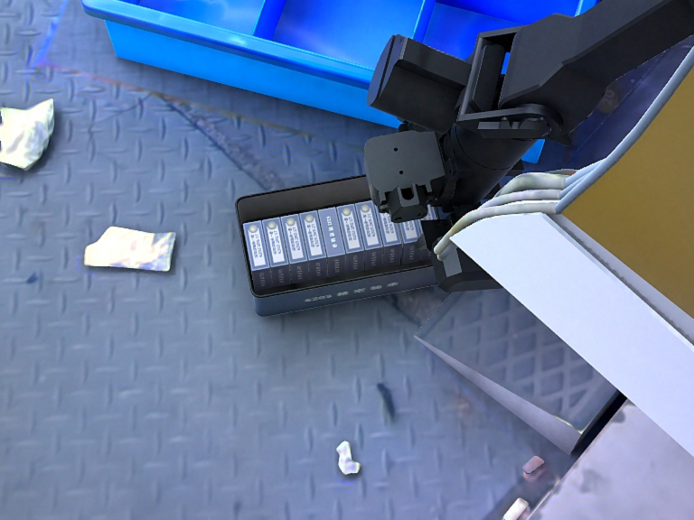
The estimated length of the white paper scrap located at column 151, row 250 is 0.07 m.
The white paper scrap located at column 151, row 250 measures 0.04 m across.
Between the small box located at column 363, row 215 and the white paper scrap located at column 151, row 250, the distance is 0.19 m.
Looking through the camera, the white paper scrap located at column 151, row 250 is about 1.22 m away.
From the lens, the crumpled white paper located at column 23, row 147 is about 1.24 m away.
